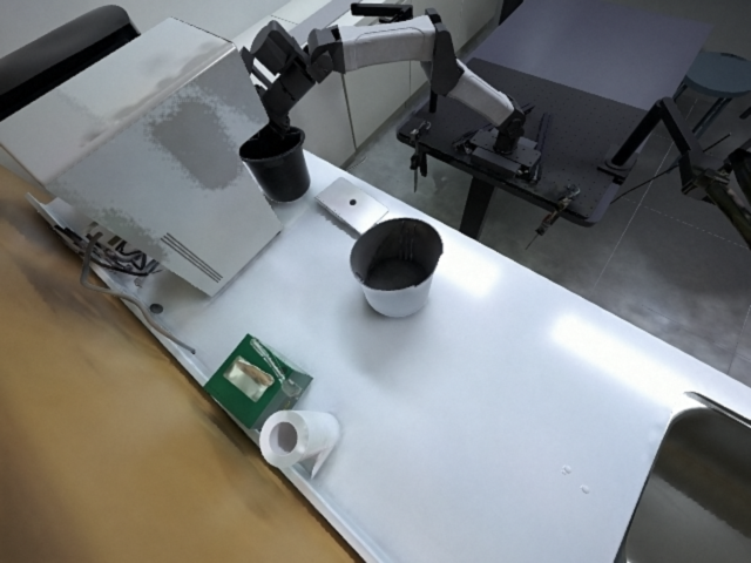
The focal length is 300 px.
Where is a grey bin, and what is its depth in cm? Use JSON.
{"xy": [410, 265], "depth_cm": 69.0}
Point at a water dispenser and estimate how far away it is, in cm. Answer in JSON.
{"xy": [126, 127], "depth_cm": 40.6}
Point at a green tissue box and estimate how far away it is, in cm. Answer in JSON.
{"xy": [247, 395], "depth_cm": 49.4}
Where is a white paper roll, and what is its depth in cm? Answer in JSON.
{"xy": [284, 436], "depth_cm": 42.1}
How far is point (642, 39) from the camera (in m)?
1.130
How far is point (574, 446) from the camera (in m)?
0.520
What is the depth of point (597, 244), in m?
1.613
